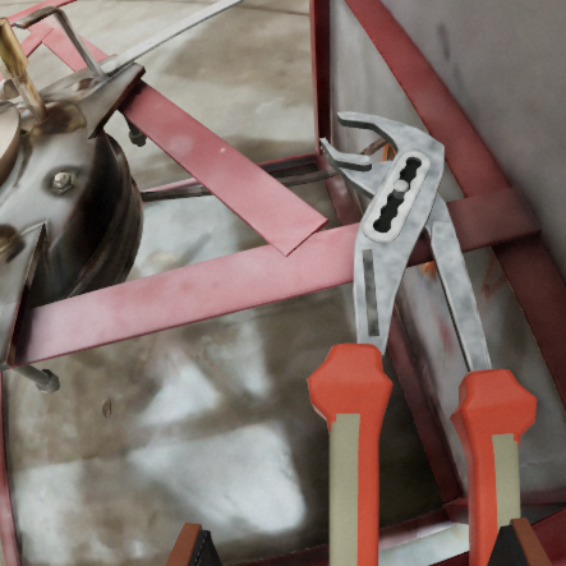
[INFO] Euclidean distance to the red handled pliers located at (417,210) from fingertips: 147 mm.
[INFO] Euclidean distance to point (179,161) from fingertips: 211 mm.
[INFO] Euclidean distance to point (51,225) from fingertips: 209 mm.
